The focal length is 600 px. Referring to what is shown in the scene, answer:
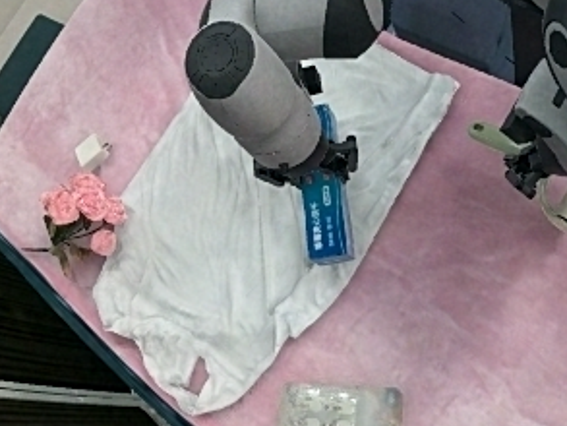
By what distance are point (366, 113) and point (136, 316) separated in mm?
477

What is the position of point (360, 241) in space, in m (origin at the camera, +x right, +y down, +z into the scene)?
(0.108, 0.039, 0.830)

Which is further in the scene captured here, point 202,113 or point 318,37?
point 202,113

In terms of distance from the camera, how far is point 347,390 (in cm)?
78.2

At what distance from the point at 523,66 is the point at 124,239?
2.549ft

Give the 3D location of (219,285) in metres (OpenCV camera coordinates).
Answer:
(-0.096, 0.110, 0.895)

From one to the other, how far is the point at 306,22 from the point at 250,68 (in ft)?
0.275

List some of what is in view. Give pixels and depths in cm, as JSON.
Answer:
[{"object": "pink artificial roses", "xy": [84, 202], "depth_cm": 91.6}, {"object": "blue box", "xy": [324, 231], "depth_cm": 76.5}]

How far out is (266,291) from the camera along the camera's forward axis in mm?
857

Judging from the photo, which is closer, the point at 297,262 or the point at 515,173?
the point at 515,173

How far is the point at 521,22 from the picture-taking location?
0.885 m

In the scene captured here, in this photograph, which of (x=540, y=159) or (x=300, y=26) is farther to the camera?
(x=540, y=159)

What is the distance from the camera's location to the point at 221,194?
933mm

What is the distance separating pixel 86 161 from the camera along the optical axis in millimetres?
1038

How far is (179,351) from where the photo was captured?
88.4 centimetres

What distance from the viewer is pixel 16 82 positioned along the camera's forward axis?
1.639 metres

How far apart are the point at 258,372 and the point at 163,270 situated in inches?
9.23

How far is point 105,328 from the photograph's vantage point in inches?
35.88
